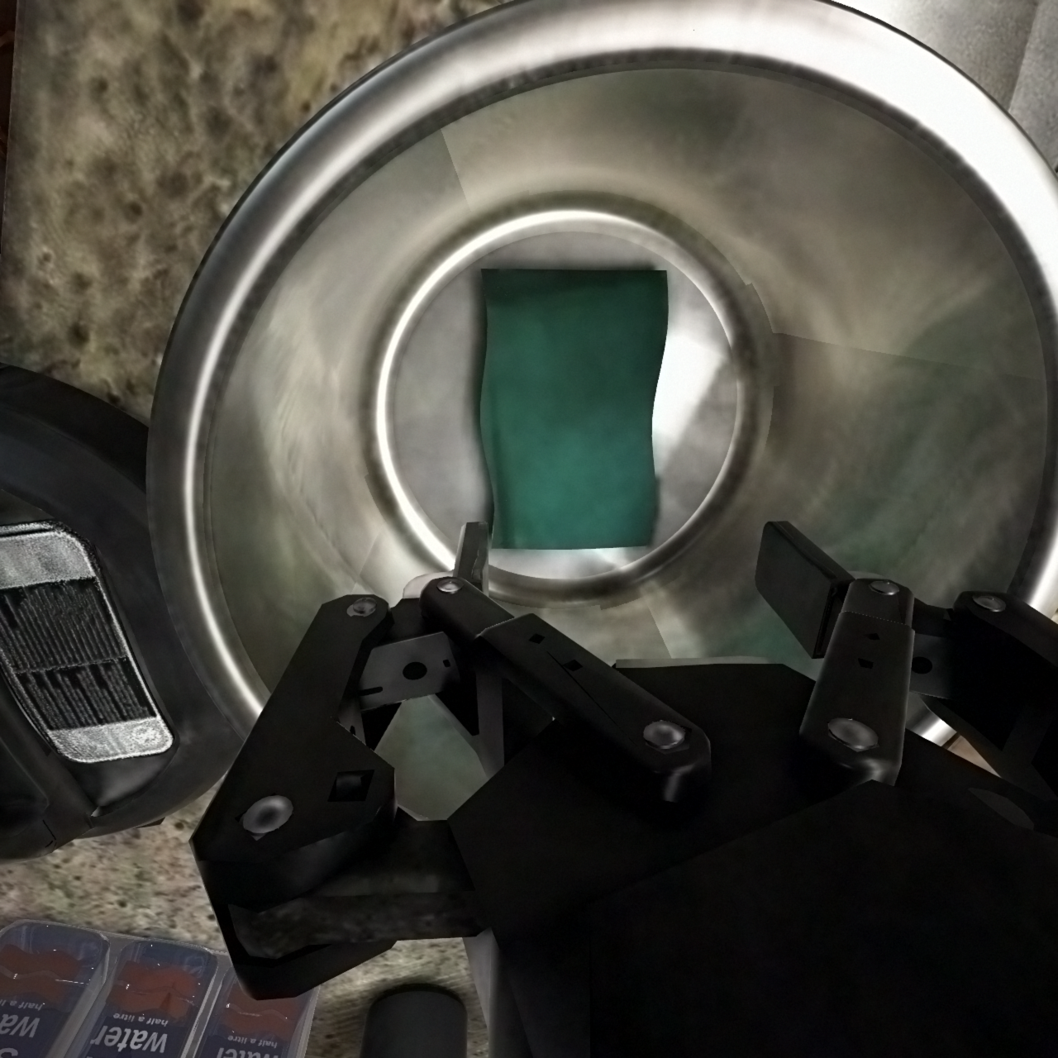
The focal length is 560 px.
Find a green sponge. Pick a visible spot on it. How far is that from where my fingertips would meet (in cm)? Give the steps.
Where the fingertips would meet: pixel (618, 538), depth ~ 17.3 cm
Green sponge: pixel (564, 467), depth ~ 23.7 cm
Ahead = object depth - fingertip depth = 23.7 - 17.3 = 6.4 cm
Right of the fingertips ~ -1.3 cm
Down from the fingertips ~ -2.9 cm
Straight-line distance = sqrt(ahead**2 + right**2 + down**2) = sqrt(6.4**2 + (-1.3)**2 + (-2.9)**2) = 7.1 cm
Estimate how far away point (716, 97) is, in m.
0.101
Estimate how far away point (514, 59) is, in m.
0.083
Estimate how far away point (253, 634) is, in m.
0.130
